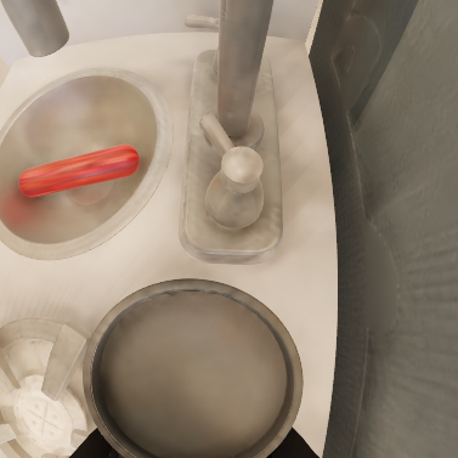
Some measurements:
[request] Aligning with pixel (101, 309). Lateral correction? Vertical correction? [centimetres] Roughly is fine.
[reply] Move 6 cm to the left and 3 cm up to align with pixel (101, 309).
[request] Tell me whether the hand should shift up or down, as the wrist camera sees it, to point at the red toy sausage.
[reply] Camera frame says up.
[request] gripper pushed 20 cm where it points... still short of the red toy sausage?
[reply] no
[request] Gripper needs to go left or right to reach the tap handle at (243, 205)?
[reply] Should be right.
